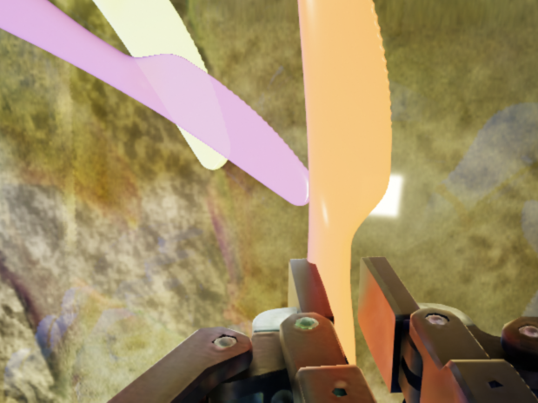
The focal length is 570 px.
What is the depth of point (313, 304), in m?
0.14
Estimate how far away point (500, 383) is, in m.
0.10
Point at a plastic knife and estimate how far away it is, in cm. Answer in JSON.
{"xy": [242, 125], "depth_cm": 20.3}
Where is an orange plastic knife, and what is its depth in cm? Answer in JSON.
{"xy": [361, 183], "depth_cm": 15.2}
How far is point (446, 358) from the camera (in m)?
0.11
